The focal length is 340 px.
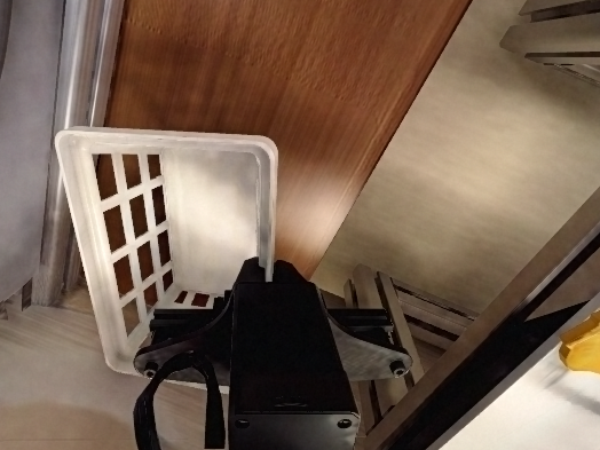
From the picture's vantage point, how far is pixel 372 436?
0.829 feet

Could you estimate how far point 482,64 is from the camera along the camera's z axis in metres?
0.322

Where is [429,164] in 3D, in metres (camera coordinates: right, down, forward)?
(0.122, -0.059, 0.360)

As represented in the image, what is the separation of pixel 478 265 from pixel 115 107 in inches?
15.21

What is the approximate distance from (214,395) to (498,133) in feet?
1.137

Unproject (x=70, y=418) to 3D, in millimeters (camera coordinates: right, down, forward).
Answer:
(-136, 115, 186)

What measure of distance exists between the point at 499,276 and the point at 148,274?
1.204 ft

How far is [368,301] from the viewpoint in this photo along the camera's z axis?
1.140ft

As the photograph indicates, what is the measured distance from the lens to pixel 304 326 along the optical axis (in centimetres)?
9.8

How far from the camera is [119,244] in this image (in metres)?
0.252

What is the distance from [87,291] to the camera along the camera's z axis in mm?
264

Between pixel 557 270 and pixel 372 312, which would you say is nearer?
pixel 372 312

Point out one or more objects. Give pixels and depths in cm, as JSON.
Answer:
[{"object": "white basket", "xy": [226, 216], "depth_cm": 21.8}]

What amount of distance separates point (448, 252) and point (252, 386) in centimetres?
36.4

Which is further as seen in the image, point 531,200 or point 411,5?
point 531,200

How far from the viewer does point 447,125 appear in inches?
13.54

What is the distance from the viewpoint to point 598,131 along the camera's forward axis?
34.7 centimetres

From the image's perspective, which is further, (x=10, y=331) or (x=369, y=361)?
(x=10, y=331)
